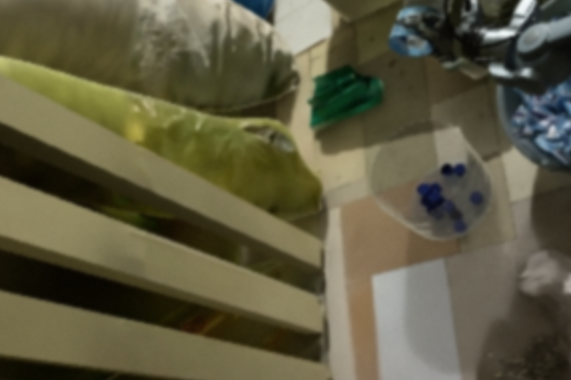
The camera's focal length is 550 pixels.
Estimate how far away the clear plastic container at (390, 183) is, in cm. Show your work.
Physical size ≈ 28.0 cm
Opposite edges: (389, 140), (475, 225)
Apparent size = √((475 − 389)² + (225 − 140)²) = 121 px
Distance = focal length × physical size ÷ apparent size = 550 × 28.0 ÷ 121 = 127.3 cm
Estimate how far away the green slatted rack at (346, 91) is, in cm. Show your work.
Physical size ≈ 20.4 cm
Opposite edges: (311, 105), (376, 78)
Apparent size = √((376 − 311)² + (105 − 78)²) = 70 px
Distance = focal length × physical size ÷ apparent size = 550 × 20.4 ÷ 70 = 160.3 cm
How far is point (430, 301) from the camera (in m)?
1.299
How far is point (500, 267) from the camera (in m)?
1.220
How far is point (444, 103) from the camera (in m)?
1.425
